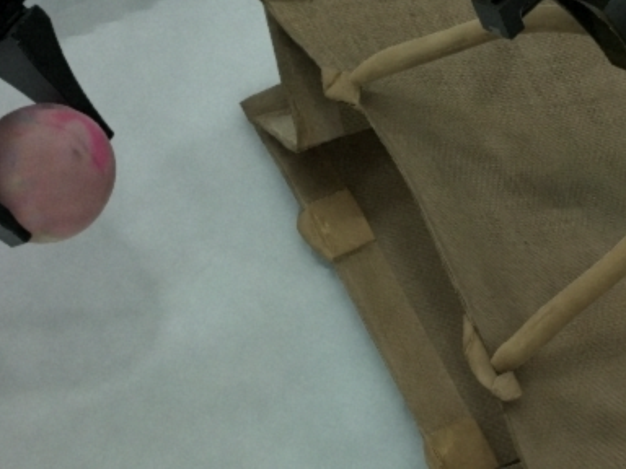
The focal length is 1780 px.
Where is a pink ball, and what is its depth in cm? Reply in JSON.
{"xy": [72, 175], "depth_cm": 83.8}
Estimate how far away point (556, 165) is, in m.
0.95
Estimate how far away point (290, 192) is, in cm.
101.9
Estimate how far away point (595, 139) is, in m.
0.98
